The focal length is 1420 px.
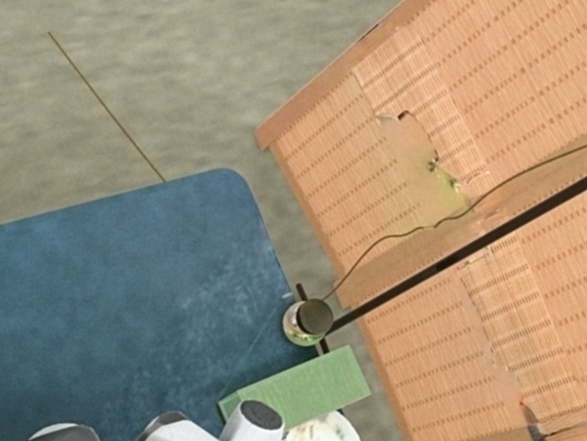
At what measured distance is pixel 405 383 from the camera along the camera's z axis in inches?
133.13

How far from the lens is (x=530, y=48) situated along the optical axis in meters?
2.664

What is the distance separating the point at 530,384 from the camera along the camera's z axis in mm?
2963

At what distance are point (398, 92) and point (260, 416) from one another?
114.4cm

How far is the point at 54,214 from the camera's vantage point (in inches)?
99.07

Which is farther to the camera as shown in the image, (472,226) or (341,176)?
(341,176)

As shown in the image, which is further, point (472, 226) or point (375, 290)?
point (375, 290)

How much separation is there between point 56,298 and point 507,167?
0.952 meters

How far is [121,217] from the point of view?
101.06 inches

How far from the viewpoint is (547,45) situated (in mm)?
2626

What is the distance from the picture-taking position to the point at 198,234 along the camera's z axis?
2619mm

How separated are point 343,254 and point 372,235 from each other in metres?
0.156

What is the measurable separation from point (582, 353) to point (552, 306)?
0.364 ft

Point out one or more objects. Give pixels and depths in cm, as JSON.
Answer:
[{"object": "jar", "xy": [296, 335], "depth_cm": 258.5}, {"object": "green box", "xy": [328, 377], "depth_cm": 252.3}]

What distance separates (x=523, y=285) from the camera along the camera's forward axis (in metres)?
2.901

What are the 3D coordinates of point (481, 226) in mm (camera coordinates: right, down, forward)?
(391, 12, 2963)

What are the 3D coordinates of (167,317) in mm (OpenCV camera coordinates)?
(-225, 173, 2540)

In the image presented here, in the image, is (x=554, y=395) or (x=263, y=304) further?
(x=554, y=395)
